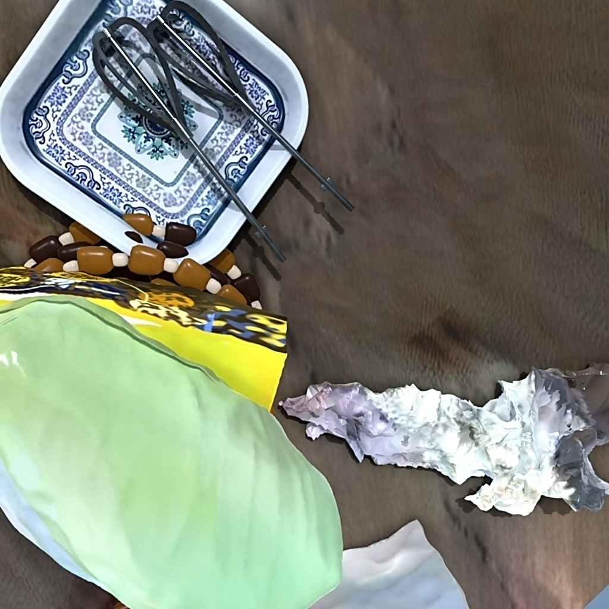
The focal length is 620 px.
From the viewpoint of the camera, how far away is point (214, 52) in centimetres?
37.2

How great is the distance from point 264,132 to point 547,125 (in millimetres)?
196

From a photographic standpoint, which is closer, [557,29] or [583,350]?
[557,29]

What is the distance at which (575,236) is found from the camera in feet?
1.47

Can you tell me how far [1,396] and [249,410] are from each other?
0.12 meters

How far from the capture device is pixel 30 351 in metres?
0.25

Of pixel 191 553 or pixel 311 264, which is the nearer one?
pixel 191 553

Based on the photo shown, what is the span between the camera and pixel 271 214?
15.94 inches

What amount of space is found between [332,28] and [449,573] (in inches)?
13.96

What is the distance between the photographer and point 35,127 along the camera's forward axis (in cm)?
36.4

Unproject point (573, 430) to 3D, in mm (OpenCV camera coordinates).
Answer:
(199, 93, 461)

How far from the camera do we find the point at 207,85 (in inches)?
13.92

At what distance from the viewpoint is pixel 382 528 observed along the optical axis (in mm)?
466

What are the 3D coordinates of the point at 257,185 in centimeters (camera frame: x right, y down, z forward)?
(-2.8, -7.2, 37.7)

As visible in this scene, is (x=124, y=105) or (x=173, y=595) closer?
(x=173, y=595)

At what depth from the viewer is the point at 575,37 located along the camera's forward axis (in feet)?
1.38

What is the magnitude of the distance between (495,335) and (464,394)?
0.159 ft

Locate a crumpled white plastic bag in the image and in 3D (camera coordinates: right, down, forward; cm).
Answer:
(523, 462), at (15.6, 11.3, 44.5)

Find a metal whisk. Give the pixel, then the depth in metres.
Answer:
(106,37), 0.348 metres
